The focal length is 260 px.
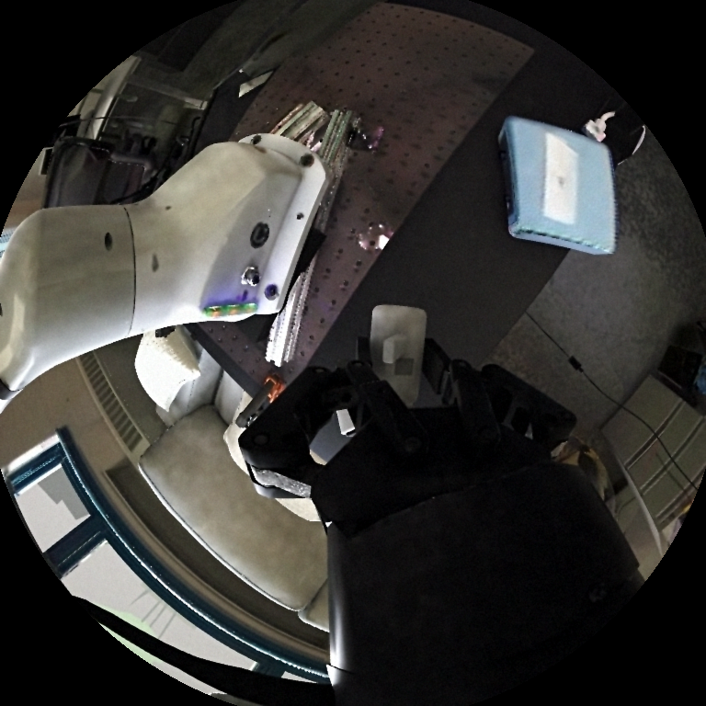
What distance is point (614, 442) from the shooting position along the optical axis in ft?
2.164

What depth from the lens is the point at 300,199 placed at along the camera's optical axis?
0.201 m

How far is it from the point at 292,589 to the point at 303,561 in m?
0.140

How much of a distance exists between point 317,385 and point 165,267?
14.0 cm

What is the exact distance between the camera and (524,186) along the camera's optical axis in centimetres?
15.4

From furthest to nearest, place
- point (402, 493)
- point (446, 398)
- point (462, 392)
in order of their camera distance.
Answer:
point (446, 398) > point (462, 392) > point (402, 493)

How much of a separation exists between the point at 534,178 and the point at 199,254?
0.284 m

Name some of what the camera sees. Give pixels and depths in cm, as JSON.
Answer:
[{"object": "black orange clamp", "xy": [273, 380], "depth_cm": 33.0}, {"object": "small cream pillow", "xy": [170, 353], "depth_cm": 68.4}]

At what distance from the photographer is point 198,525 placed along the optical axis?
694mm

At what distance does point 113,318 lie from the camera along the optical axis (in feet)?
0.376

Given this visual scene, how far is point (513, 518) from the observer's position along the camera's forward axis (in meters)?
0.029

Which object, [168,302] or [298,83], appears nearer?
[168,302]

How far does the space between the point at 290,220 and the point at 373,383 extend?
0.187m

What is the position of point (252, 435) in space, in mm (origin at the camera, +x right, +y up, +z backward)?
(-32, -26, -75)

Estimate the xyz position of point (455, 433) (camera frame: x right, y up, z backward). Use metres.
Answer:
(0.036, -0.028, -0.081)

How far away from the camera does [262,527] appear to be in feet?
2.554

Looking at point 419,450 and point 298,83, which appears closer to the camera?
point 419,450

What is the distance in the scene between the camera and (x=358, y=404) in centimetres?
10.5
